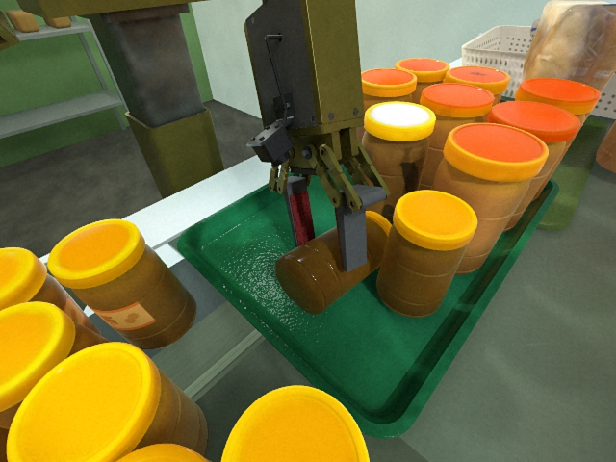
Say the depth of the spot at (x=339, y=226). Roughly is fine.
0.24 metres
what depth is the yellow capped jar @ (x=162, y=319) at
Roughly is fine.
0.24 metres
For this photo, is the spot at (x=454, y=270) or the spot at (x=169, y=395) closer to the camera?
the spot at (x=169, y=395)
